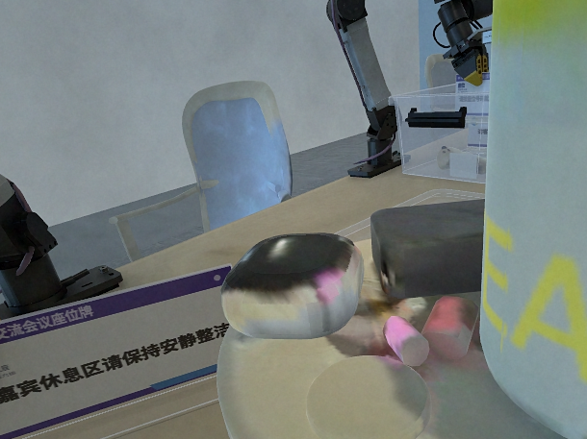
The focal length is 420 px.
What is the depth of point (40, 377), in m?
0.313
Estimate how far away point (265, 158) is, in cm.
139.1
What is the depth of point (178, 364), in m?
0.352
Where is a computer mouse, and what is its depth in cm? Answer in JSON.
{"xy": [277, 288], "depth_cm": 14.4}
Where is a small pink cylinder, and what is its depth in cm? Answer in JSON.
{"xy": [400, 331], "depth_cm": 13.8}
